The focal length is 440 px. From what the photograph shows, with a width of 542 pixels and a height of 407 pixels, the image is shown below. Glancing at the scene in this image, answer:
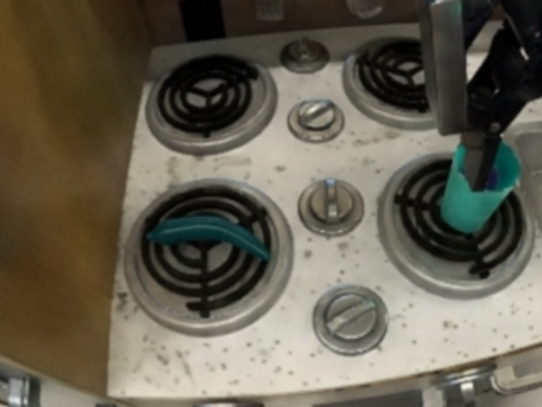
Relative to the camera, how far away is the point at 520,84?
0.138 metres

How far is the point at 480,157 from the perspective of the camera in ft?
0.586

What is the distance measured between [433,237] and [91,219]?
25.3 centimetres

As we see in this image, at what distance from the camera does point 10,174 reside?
206mm

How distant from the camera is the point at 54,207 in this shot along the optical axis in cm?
25.2

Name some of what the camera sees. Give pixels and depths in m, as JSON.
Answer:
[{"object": "stove knob", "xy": [342, 313], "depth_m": 0.289}, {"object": "round hanging utensil", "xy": [362, 0], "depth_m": 0.385}]

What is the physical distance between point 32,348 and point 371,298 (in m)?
0.216

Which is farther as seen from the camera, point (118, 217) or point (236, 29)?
point (236, 29)

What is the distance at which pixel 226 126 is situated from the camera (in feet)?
1.297

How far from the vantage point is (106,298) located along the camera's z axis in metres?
0.317

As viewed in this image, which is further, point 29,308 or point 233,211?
point 233,211

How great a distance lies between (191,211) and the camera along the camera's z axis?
350 mm

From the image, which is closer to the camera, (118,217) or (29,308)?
(29,308)

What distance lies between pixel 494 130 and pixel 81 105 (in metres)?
0.271

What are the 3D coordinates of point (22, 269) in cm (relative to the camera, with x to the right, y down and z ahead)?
(-13.2, 3.9, 21.0)

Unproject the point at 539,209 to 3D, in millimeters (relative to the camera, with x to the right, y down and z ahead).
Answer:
(230, 12, 332)

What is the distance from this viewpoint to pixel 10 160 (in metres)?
0.206

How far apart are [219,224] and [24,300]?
149 mm
